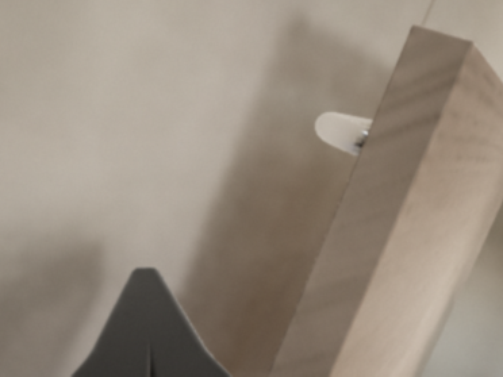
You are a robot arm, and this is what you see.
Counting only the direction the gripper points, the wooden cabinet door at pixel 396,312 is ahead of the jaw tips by 0.041 metres.
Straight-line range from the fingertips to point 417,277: 0.105 metres.
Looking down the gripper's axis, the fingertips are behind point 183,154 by 0.031 metres.
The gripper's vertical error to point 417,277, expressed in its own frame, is 0.044 metres down.
